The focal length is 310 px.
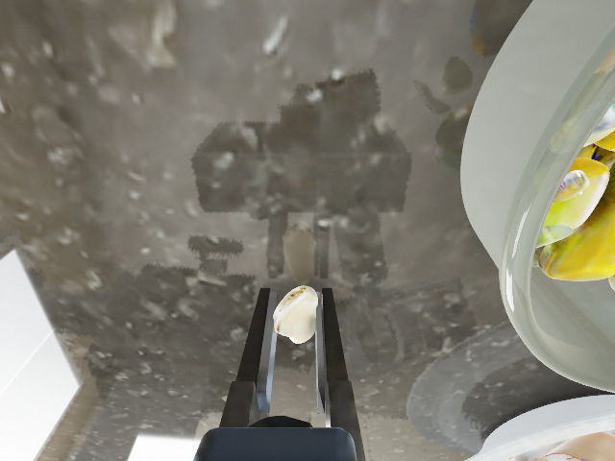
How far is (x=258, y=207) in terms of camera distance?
0.398ft

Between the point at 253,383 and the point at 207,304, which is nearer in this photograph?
the point at 253,383

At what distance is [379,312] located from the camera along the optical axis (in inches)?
6.07

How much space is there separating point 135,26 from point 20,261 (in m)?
0.115

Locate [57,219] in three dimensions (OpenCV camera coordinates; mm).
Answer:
(-99, -4, 124)

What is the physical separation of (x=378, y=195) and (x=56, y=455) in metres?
0.324

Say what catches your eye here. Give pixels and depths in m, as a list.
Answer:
- peeled cream garlic clove (295, 320): 0.116 m

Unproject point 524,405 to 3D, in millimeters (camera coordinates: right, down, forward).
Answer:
(141, 114, 204)

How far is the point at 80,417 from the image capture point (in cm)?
21.4

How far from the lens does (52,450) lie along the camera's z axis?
0.800 ft

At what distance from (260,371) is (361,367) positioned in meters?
0.099

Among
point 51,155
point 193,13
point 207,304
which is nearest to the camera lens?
point 193,13

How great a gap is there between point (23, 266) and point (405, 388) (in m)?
0.209

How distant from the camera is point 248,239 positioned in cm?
13.0

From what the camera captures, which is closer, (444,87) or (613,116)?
(613,116)

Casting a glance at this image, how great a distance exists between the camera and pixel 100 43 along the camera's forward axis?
91 millimetres

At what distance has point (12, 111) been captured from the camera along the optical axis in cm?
10.1

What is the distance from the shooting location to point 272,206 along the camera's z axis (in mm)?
121
